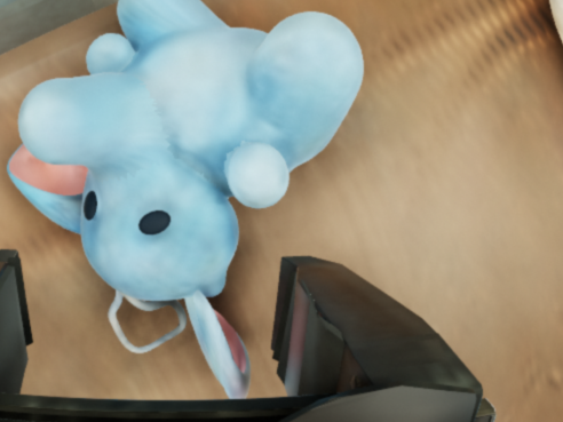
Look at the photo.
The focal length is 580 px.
For the point at (x=302, y=104) and the point at (x=77, y=30), whose distance to the camera is larger?
the point at (x=77, y=30)
Straight-line distance, the point at (x=115, y=310) to the point at (x=232, y=32) (mm)?
63 millimeters
What's the depth of the point at (x=491, y=209) in this frame (mm)?
147 millimeters
What is the depth value of the point at (x=303, y=272) (mm)?
107 millimeters
Verify: the point at (x=438, y=158) has smaller depth from the camera than the point at (x=115, y=310).
nope
Give the depth of the point at (x=232, y=32) relative to the camera. Use mm.
108 millimeters
